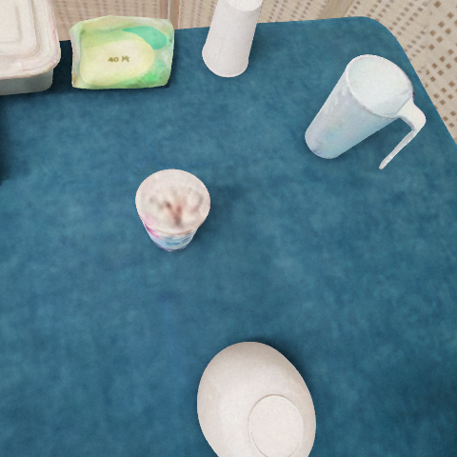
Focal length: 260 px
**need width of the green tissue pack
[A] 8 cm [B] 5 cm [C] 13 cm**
[C]

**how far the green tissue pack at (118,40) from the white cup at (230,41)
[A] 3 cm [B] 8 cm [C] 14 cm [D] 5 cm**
[C]

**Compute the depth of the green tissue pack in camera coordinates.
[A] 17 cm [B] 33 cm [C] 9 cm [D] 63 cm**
[B]

